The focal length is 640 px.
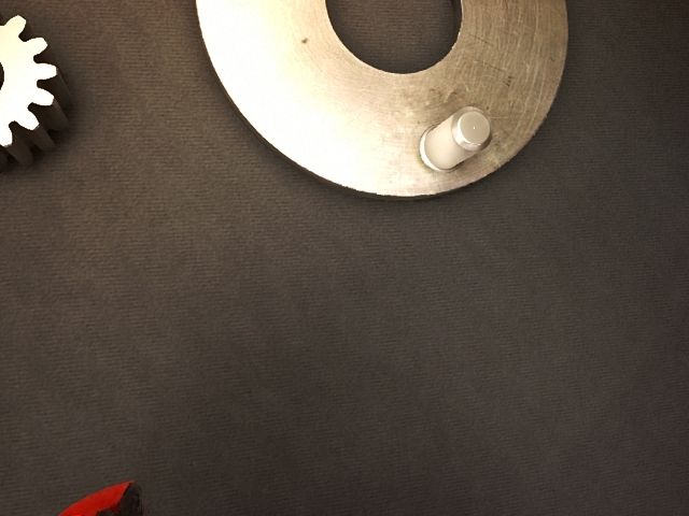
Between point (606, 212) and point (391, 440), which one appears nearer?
point (391, 440)

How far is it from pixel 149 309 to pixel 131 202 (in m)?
0.035

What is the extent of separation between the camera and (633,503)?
0.782ft

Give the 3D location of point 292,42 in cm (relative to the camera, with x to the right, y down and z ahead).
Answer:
(-1.7, -7.2, 21.4)

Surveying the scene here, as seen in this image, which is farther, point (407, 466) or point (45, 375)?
point (407, 466)

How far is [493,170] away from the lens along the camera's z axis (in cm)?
22.8

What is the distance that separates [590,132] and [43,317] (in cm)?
20.6

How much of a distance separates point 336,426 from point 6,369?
0.339ft

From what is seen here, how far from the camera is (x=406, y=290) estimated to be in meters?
0.224

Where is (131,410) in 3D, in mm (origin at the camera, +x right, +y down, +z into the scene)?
(-66, 47, 198)

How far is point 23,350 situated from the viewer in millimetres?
192

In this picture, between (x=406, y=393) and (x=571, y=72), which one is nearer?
(x=406, y=393)

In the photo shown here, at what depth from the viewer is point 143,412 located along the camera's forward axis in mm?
199

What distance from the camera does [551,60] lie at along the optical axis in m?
0.238

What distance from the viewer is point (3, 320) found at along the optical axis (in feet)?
0.630

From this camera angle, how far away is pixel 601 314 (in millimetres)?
242

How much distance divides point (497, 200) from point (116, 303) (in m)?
0.138

